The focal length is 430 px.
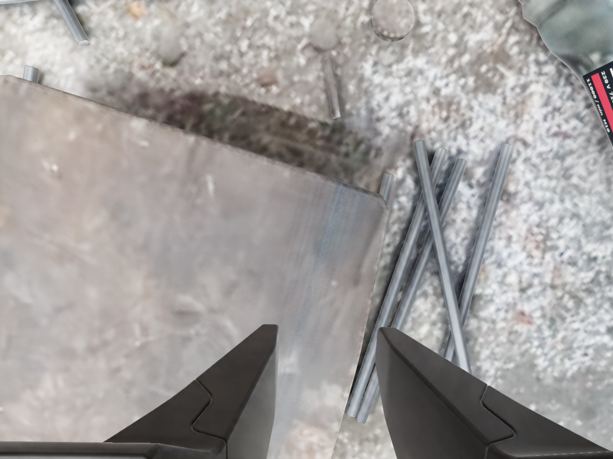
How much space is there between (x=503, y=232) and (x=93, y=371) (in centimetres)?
21.0

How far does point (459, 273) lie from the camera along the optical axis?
23.6 centimetres

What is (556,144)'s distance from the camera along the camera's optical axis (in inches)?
9.29

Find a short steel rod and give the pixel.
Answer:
[465,302]

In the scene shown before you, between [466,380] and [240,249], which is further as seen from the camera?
[240,249]

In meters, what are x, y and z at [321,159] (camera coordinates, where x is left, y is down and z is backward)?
(-0.008, -0.038, -0.234)

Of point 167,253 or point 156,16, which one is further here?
point 156,16

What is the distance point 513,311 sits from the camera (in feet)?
0.765

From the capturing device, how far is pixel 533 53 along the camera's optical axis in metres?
0.235

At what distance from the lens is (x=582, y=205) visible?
0.231m

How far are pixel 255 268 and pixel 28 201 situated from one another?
0.087 metres

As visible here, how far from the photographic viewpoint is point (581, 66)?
0.209m

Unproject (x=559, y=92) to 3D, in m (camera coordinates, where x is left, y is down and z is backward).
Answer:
(-0.140, -0.076, -0.236)

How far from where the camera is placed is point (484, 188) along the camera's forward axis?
23.7 cm

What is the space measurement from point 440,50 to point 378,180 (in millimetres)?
80

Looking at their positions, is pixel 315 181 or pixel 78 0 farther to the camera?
pixel 78 0

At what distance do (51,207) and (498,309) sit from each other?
0.220 meters

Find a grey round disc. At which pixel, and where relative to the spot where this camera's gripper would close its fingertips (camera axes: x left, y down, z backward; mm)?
(395,12), offset (-43, -146, -120)

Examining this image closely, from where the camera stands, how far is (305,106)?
0.233 meters
